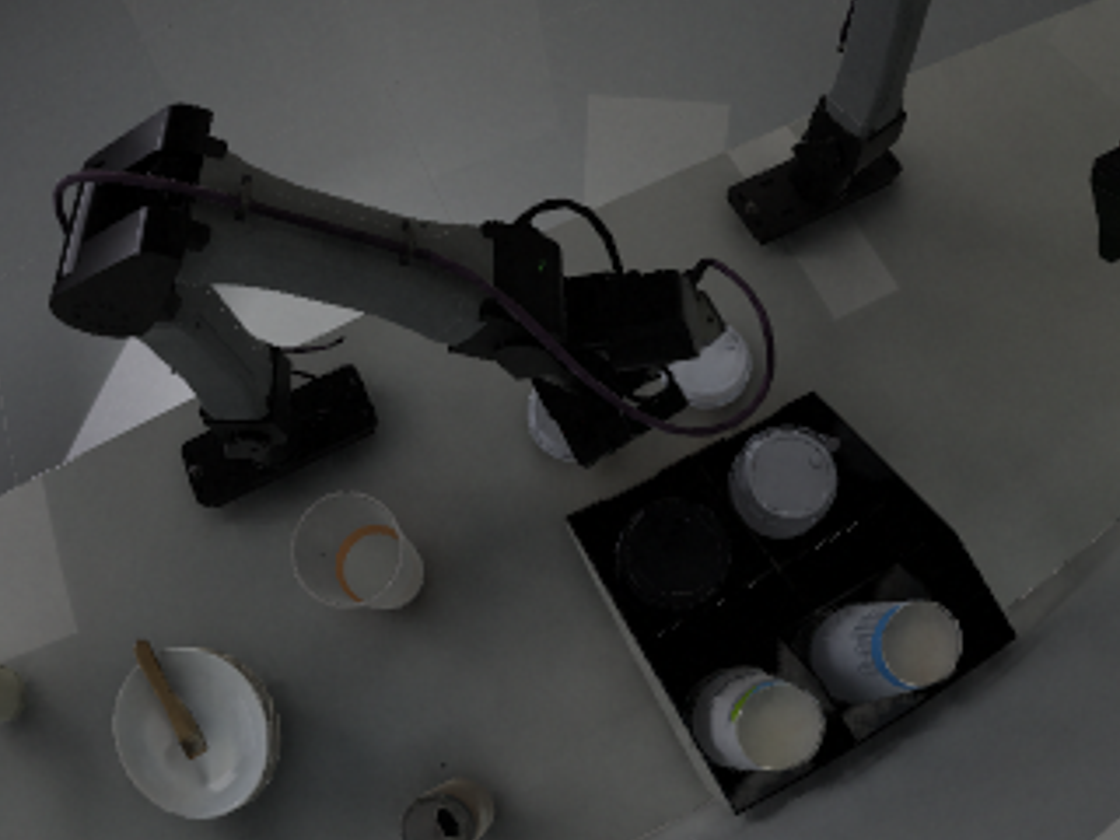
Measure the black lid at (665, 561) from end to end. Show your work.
Physical size ≈ 8.9 cm
Endpoints: (634, 594), (713, 514)
Apparent size = √((713 - 634)² + (594 - 514)²) = 112 px
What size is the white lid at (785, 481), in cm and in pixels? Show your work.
Physical size ≈ 9.0 cm
Endpoints: (782, 531), (789, 430)
Apparent size = √((789 - 782)² + (531 - 430)²) = 101 px
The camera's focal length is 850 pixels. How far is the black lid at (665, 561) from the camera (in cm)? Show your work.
Depth = focal length · physical size / apparent size = 850 · 8.9 / 112 = 67.5 cm
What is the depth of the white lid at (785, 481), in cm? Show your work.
Depth = focal length · physical size / apparent size = 850 · 9.0 / 101 = 75.7 cm
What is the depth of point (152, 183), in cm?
36.8
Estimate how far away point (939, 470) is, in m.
0.787
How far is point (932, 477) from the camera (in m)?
0.784
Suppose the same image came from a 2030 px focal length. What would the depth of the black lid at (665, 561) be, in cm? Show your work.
Depth = focal length · physical size / apparent size = 2030 · 8.9 / 112 = 161.3 cm
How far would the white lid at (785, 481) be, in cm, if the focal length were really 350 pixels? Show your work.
Depth = focal length · physical size / apparent size = 350 · 9.0 / 101 = 31.2 cm
